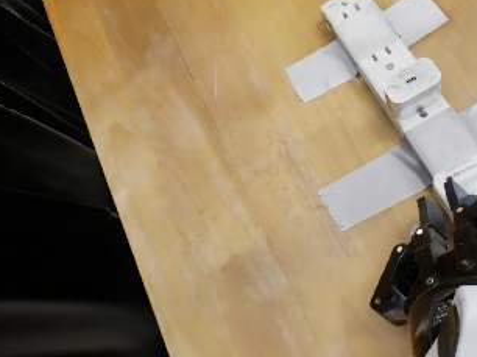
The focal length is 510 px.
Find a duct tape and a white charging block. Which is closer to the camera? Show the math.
Duct tape: pixel (354, 194), depth ~ 49.4 cm
White charging block: pixel (402, 86), depth ~ 42.7 cm
Compare the depths: 42.7 < 49.4
Closer: white charging block
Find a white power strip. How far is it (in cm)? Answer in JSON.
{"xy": [385, 58], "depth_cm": 48.1}
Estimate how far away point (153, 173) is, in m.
0.607
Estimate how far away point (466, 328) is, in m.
0.225
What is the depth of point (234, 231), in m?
0.545
